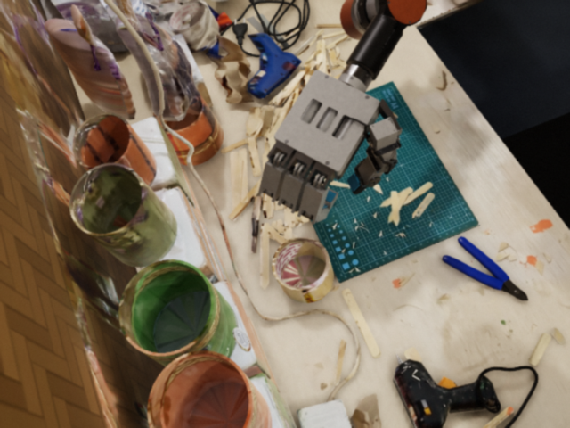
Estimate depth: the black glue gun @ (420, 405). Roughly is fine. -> 87 centimetres
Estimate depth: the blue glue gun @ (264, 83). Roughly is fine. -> 116 centimetres
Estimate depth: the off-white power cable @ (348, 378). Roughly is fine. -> 92 centimetres
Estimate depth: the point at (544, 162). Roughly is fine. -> 142 centimetres
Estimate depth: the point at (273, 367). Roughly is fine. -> 95 centimetres
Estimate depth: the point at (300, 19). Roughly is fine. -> 124 centimetres
